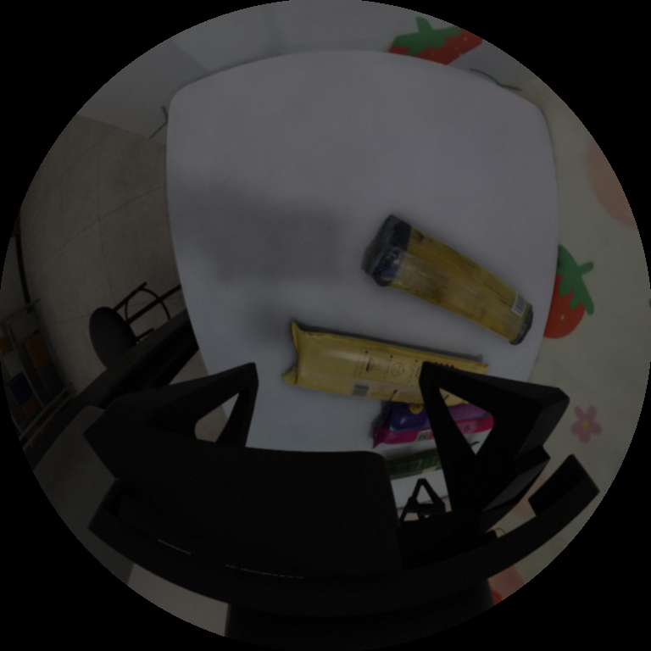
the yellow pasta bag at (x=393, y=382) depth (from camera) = 28 centimetres
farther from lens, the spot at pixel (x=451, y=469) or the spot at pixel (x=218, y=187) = The spot at pixel (x=218, y=187)
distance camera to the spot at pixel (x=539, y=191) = 19 centimetres
